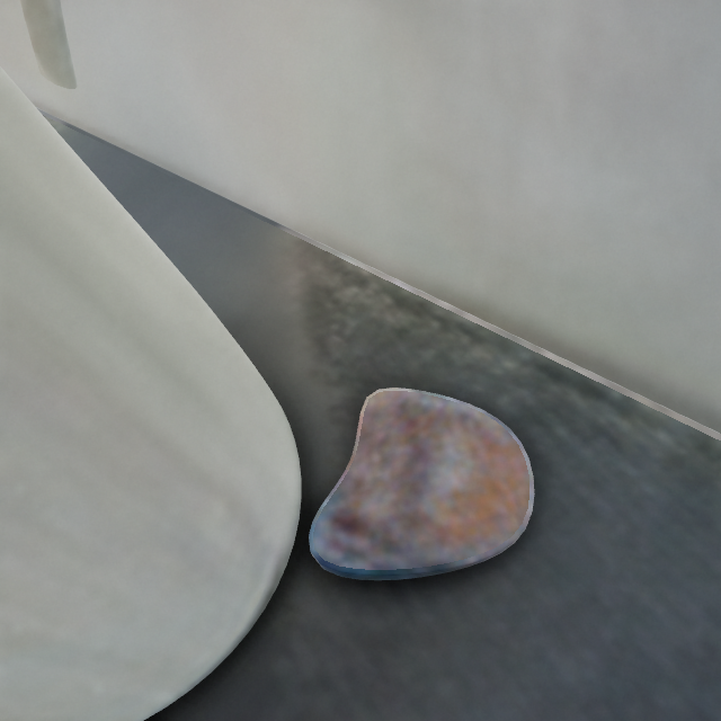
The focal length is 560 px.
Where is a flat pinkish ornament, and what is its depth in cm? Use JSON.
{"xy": [407, 524], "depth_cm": 14.9}
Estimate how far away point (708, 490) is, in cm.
15.4
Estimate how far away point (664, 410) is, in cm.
16.8
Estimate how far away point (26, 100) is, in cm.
8.2
